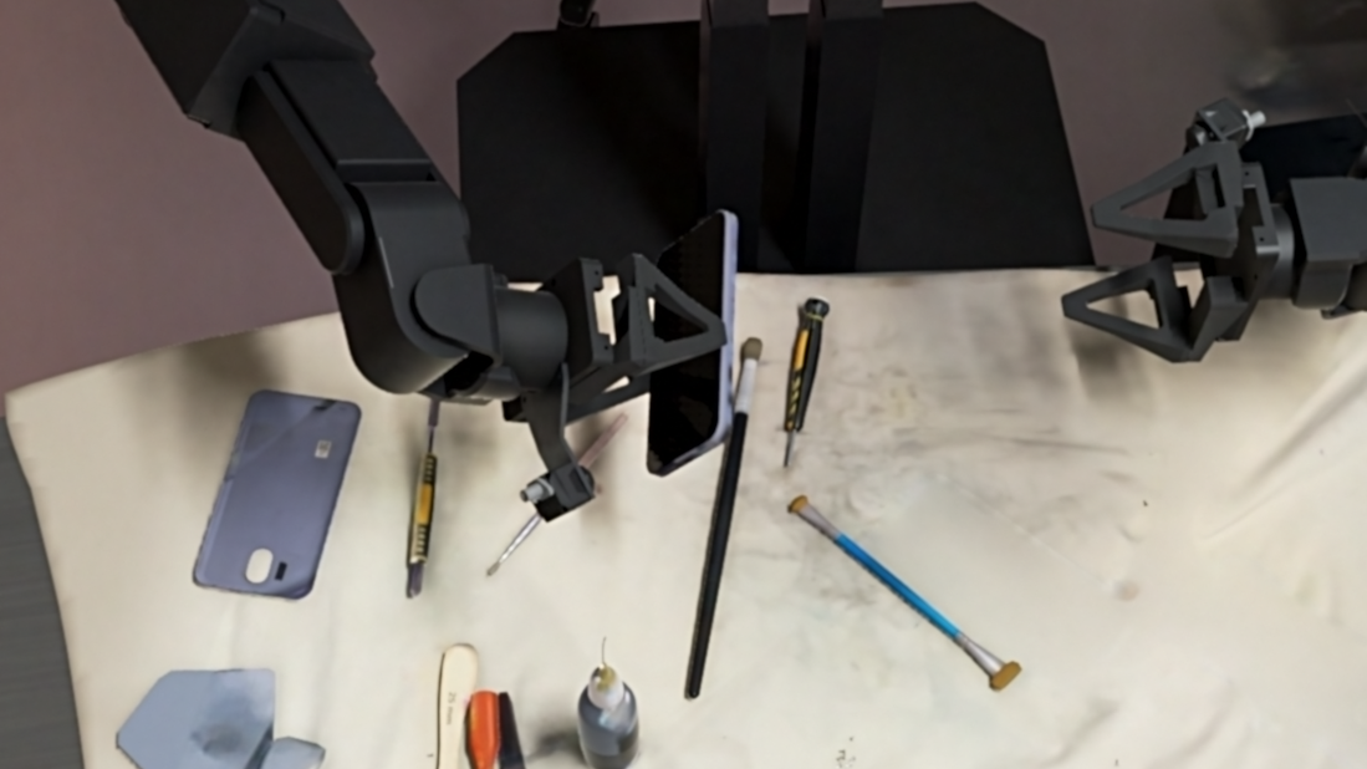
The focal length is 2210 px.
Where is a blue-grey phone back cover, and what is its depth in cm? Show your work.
Pixel: (270, 463)
Endpoints: (224, 478), (335, 510)
Size in pixels = √((335 - 224)² + (510 - 478)²) = 116 px
Actual size ≈ 7.8 cm
Distance from the camera = focal length · actual size / size in pixels = 2210 · 7.8 / 116 = 148.6 cm
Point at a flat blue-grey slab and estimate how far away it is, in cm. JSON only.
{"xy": [214, 742], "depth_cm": 132.9}
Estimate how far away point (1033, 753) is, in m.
1.31
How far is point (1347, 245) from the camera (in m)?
1.26
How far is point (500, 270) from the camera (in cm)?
212.9
